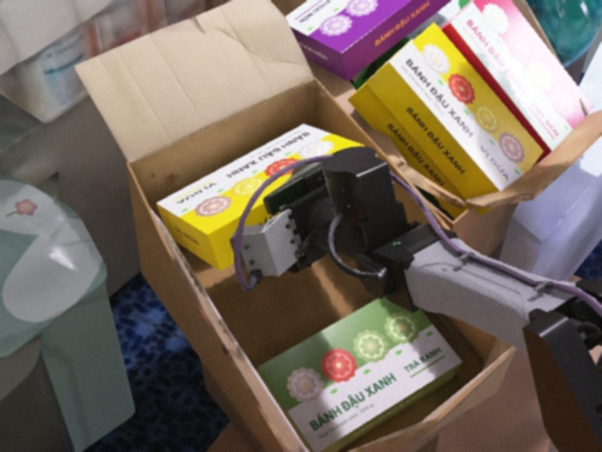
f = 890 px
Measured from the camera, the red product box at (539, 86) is 1.260m away.
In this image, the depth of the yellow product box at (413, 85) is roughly 1.133m.
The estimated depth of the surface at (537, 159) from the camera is 1.257m.
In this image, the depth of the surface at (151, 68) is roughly 1.139m.
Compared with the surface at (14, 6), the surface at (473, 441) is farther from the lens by 0.372m.
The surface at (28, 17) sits 1.075m from the camera.
